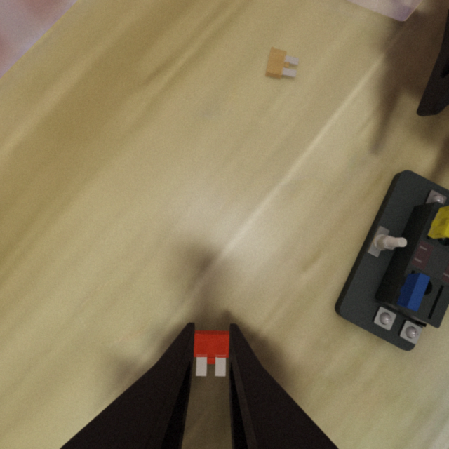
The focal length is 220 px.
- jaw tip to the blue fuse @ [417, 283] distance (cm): 10
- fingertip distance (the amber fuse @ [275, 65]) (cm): 16
